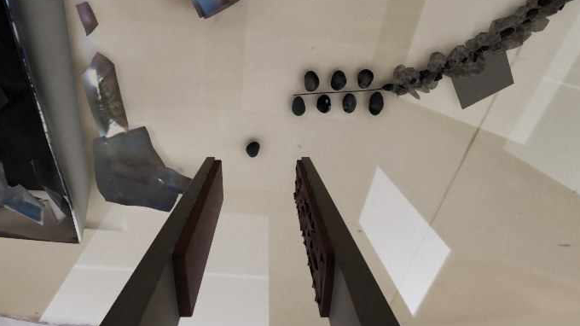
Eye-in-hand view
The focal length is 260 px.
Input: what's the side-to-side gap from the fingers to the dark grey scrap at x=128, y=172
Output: 13.1 centimetres left
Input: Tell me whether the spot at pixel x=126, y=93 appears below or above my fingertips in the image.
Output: above
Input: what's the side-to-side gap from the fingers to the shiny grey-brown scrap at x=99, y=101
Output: 14.3 centimetres left
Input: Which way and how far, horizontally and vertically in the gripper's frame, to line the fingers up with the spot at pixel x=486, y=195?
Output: 24.7 centimetres right and 9.9 centimetres down
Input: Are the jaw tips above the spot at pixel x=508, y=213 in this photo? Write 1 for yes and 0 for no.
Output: 1
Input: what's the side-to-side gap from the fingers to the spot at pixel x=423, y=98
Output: 14.7 centimetres right
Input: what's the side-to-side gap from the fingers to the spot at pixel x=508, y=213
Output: 28.2 centimetres right
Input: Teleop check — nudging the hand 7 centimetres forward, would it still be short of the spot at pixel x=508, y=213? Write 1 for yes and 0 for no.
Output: 1
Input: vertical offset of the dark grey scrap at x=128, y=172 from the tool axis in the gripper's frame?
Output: 6.2 centimetres down
